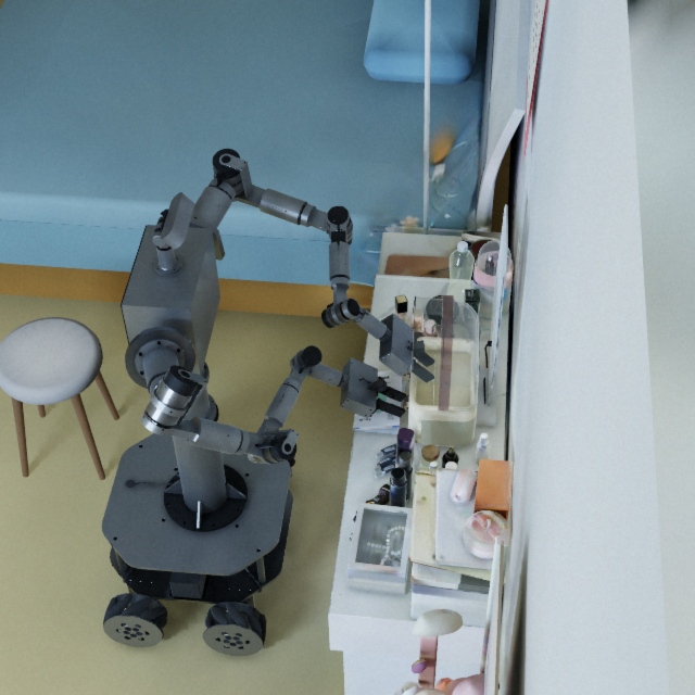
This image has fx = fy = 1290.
Not the pixel distance, the real one: how far is the cream booklet at (419, 529) from the cream cosmetic organizer at (453, 326) (metres)? No need to be exact.
approx 0.6 meters

Figure out whether the table mirror at (483, 383) or the cream booklet at (419, 529) is nearer the camera.
I'd say the cream booklet.

From the viewpoint of this shot, is the gray jewelry box at (391, 550) under 1 meter away? (yes/no)
No.

